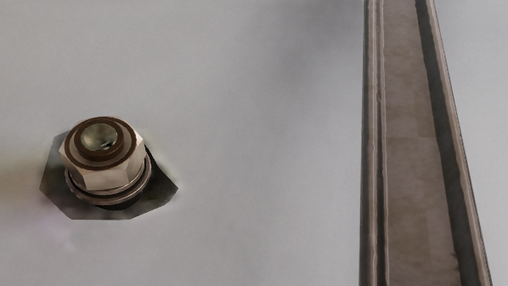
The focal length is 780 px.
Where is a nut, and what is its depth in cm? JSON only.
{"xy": [132, 155], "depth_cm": 17.3}
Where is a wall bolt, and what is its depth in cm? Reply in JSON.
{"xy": [122, 198], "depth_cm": 17.7}
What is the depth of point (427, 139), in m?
0.144
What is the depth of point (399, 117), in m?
0.150
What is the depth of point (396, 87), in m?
0.157
